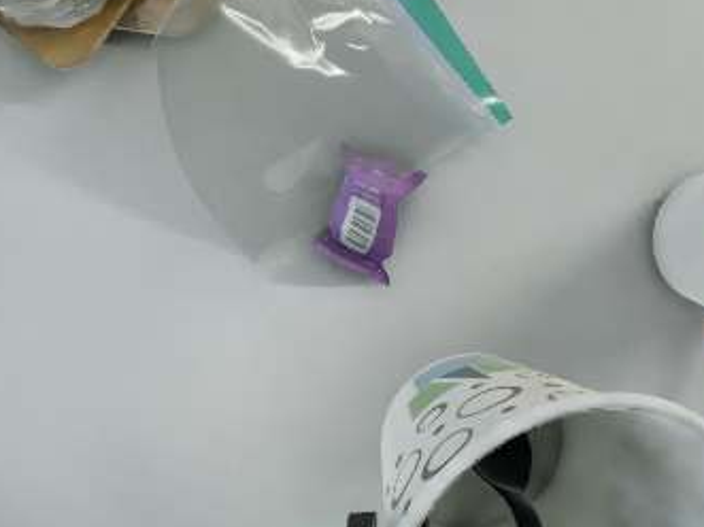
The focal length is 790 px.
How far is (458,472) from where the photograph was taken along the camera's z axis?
0.480ft

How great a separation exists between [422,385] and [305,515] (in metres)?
0.226

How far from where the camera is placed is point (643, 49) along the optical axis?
1.351ft

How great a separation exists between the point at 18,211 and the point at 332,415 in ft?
0.673

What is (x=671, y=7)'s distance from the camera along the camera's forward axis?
41.0 centimetres

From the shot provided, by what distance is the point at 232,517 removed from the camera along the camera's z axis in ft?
1.409

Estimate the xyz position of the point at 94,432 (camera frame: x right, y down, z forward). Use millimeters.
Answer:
(-144, 97, 422)

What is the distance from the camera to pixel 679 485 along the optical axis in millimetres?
183

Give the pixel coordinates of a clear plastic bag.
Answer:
(249, 35)

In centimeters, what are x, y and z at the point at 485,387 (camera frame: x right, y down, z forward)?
(3.3, 3.1, 19.5)

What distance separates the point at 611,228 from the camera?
1.381 feet

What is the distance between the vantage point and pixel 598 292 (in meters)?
0.424

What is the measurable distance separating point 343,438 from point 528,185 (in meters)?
0.171

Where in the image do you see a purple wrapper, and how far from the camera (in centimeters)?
[366,241], 40.5 centimeters

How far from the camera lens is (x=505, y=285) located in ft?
1.384
